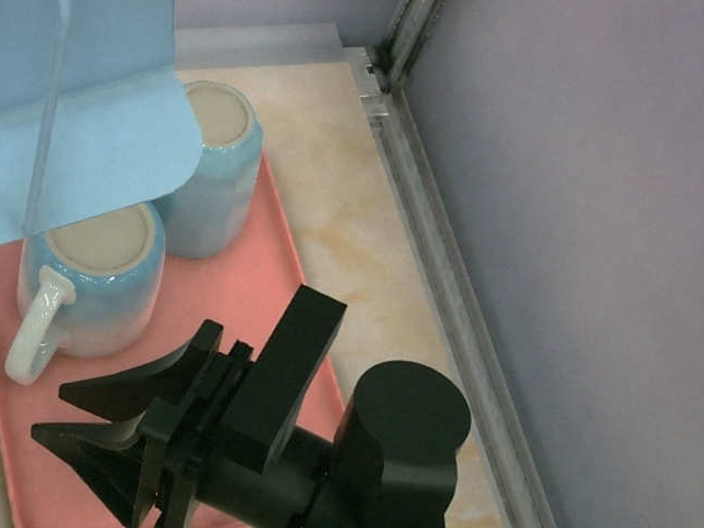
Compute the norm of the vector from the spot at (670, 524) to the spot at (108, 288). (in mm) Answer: 371 millimeters
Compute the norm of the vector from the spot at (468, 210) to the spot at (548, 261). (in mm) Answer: 126 millimeters
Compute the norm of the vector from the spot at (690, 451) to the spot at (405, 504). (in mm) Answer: 260 millimeters
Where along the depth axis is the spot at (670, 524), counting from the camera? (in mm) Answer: 808 millimeters
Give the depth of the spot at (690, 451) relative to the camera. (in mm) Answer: 781 millimeters
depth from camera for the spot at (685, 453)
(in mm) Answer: 785 millimeters
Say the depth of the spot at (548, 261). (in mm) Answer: 916 millimeters
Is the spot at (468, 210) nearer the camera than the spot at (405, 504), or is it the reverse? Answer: the spot at (405, 504)
